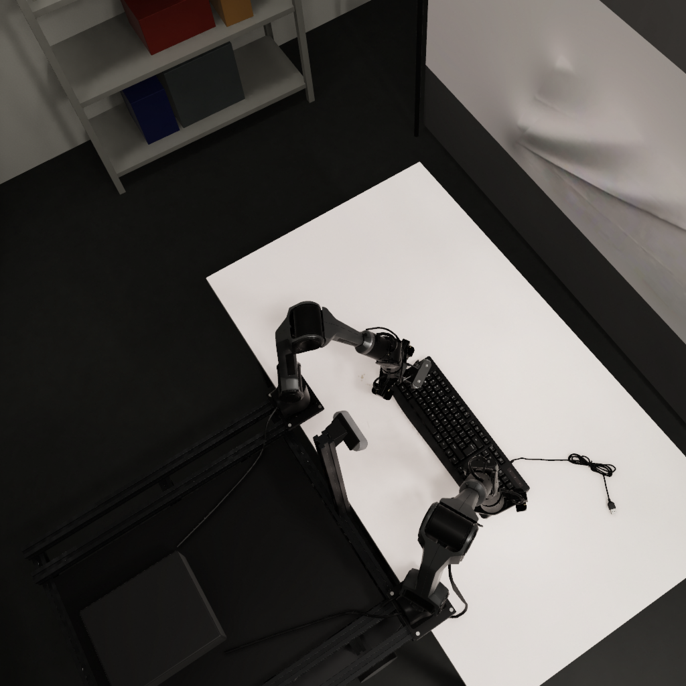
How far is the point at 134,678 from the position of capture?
1633 millimetres

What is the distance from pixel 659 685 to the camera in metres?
2.281

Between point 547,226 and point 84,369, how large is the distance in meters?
1.913

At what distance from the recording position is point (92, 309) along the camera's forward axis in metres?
3.065

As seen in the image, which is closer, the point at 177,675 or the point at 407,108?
the point at 177,675

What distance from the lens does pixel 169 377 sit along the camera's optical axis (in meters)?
2.893

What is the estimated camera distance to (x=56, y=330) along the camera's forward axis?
9.939 feet

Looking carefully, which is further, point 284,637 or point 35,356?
point 35,356

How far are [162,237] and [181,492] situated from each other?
1.631 m

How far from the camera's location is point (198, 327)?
9.808 ft

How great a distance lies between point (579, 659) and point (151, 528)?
56.54 inches

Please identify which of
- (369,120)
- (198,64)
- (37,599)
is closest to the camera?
(37,599)

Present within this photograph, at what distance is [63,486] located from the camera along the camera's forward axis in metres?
2.716

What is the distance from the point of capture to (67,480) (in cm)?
272.6

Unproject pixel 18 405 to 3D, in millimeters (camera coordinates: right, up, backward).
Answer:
(-1283, -248, -2883)

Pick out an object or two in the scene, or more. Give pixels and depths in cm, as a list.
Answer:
- keyboard usb cable (595,465): 184.1 cm

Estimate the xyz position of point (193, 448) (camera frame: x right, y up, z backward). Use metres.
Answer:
(-0.395, -0.278, -1.924)

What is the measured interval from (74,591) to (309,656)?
0.608m
